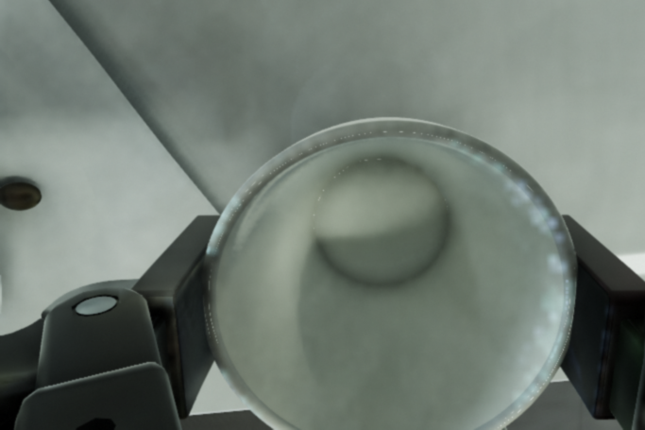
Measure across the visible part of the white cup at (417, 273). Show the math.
True size ~ 6.1 cm
Edge pixels: (201, 273), (577, 273)
Size in the image = 577 - 201 = 376 px
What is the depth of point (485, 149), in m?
0.082
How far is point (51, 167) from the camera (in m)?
0.151
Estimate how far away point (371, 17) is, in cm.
14.1
